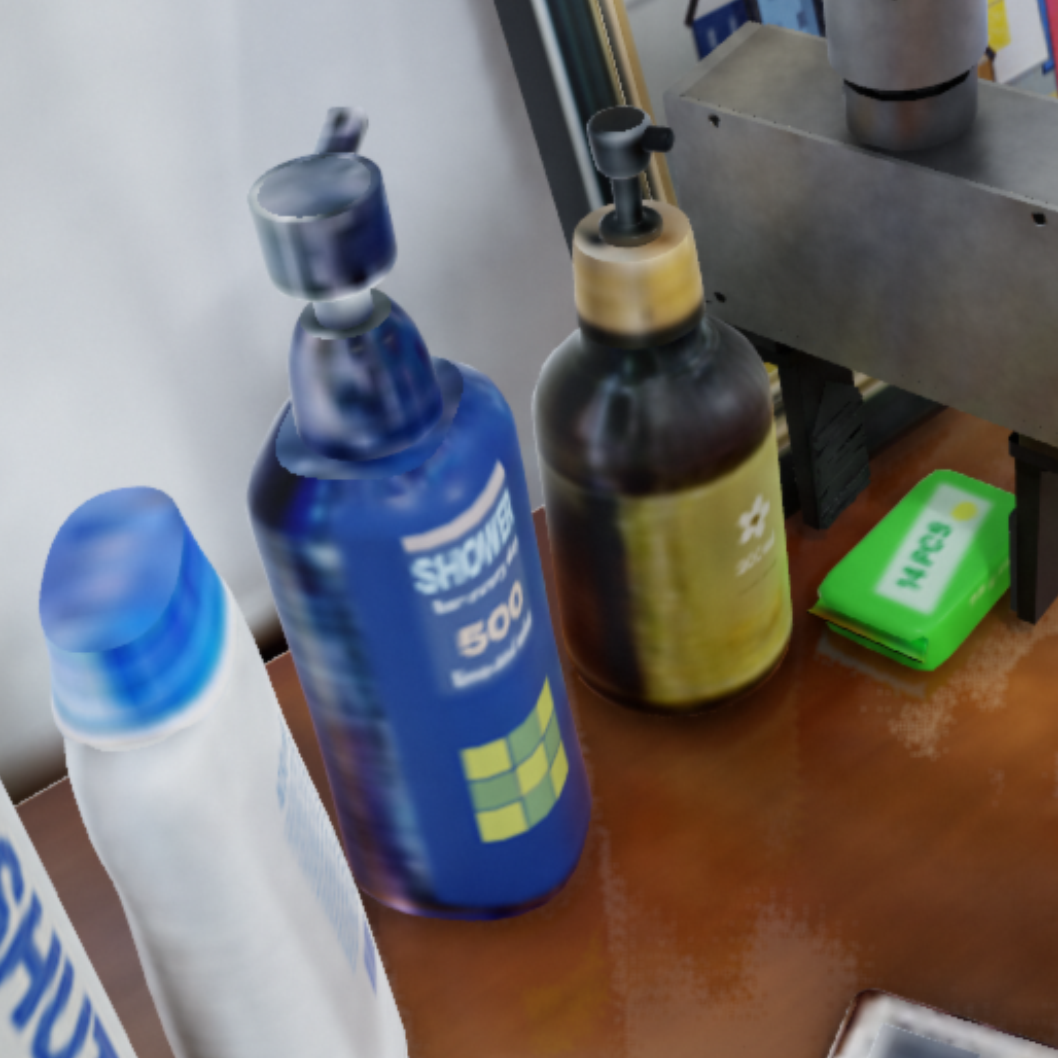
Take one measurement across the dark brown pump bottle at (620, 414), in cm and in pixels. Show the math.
Physical size ≈ 7.1 cm
Endpoints: (533, 423), (771, 399)
Size in the image = √((771 - 533)² + (423 - 399)²) = 239 px
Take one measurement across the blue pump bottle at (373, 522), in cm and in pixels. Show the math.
Physical size ≈ 7.2 cm
Endpoints: (255, 547), (528, 490)
Size in the image = √((528 - 255)² + (547 - 490)²) = 279 px
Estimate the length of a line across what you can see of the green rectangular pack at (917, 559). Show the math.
Physical size ≈ 4.9 cm
Endpoints: (876, 525), (984, 615)
Size in the image = √((984 - 876)² + (615 - 525)²) = 141 px
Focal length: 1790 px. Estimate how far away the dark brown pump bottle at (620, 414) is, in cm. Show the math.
Depth = focal length × physical size / size in the image = 1790 × 7.1 / 239 = 53.2 cm
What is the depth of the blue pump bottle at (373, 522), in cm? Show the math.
Depth = focal length × physical size / size in the image = 1790 × 7.2 / 279 = 46.2 cm
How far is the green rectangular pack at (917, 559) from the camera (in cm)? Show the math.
Depth = focal length × physical size / size in the image = 1790 × 4.9 / 141 = 62.2 cm
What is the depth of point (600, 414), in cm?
52.0
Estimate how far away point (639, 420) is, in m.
0.516
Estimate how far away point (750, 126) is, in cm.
50.5
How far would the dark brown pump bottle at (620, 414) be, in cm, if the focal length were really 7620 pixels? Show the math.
Depth = focal length × physical size / size in the image = 7620 × 7.1 / 239 = 226.4 cm
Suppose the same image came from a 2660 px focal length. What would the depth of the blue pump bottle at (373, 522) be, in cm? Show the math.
Depth = focal length × physical size / size in the image = 2660 × 7.2 / 279 = 68.6 cm
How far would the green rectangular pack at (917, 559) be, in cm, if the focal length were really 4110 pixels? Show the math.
Depth = focal length × physical size / size in the image = 4110 × 4.9 / 141 = 142.8 cm
